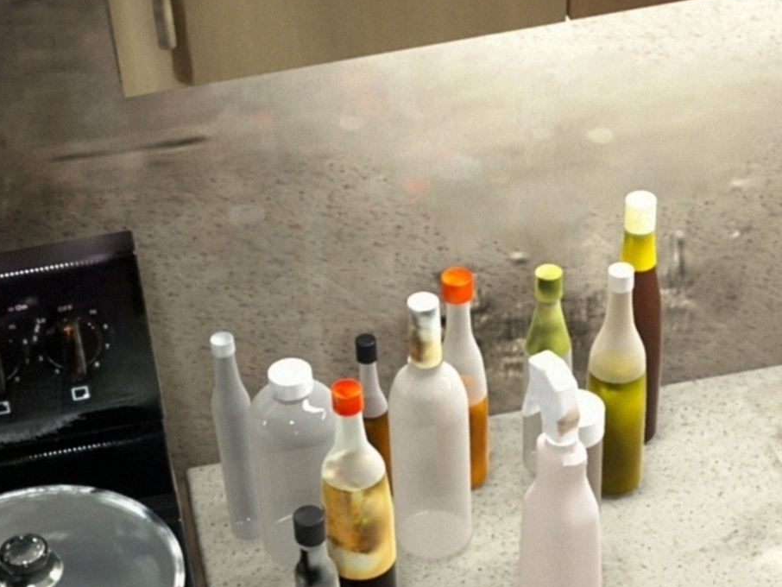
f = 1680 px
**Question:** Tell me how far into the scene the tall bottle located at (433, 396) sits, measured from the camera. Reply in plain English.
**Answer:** Seen from the camera, the tall bottle located at (433, 396) lies at a depth of 1.49 metres.

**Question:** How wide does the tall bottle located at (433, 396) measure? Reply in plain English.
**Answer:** The real width of the tall bottle located at (433, 396) is roughly 0.07 metres.

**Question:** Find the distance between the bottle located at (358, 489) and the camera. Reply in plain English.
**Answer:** The camera sees the bottle located at (358, 489) at a depth of 1.45 metres.

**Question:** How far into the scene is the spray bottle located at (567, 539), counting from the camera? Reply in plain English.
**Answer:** The photo places the spray bottle located at (567, 539) at a depth of 1.41 metres.

